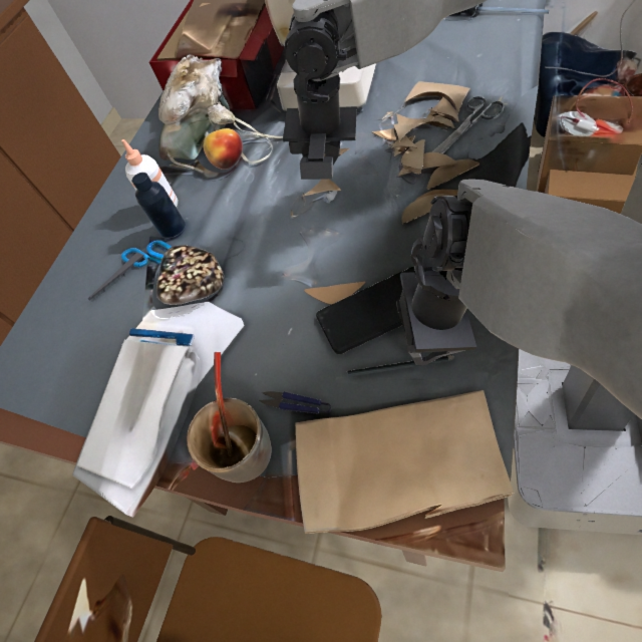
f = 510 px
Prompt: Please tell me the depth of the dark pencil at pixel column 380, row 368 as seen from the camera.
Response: 67.7 centimeters

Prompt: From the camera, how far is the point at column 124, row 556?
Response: 78.0 centimeters

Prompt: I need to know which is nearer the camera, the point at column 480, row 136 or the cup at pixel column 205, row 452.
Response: the cup at pixel column 205, row 452

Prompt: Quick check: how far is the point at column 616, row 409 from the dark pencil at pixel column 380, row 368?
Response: 69.1 centimeters

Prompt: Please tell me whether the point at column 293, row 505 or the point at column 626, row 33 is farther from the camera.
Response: the point at column 626, row 33

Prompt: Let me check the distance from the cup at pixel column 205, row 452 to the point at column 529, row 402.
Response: 91.2 centimeters

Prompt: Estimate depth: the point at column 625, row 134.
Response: 155.4 centimeters

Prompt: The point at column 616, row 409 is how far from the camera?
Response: 108.1 centimeters

